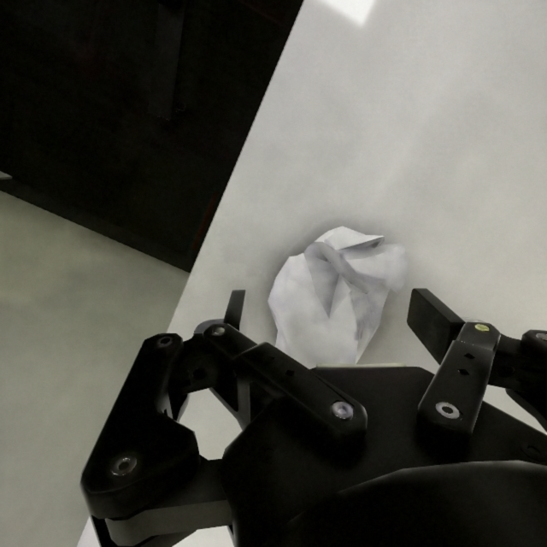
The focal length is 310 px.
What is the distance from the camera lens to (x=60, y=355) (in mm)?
516

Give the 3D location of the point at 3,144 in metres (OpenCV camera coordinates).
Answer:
(-0.848, -0.407, 0.961)

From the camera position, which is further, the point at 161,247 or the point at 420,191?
the point at 161,247

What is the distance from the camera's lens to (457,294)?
0.642 ft

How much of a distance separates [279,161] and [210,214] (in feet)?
2.983

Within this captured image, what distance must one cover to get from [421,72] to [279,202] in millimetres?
95

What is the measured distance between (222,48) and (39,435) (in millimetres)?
988

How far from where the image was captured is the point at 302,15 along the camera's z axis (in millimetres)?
144

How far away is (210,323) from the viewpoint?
0.426ft

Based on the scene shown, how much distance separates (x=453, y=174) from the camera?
0.556 ft

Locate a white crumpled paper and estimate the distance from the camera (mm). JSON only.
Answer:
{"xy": [349, 283], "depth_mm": 165}

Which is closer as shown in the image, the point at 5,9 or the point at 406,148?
the point at 406,148

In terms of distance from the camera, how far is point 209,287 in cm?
19.4

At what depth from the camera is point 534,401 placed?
0.111 meters

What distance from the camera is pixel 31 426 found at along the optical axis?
405 mm

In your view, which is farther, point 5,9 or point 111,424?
point 5,9

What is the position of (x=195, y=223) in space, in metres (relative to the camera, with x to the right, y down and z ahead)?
(-0.269, -0.172, 1.050)

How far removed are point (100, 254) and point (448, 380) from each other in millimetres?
937
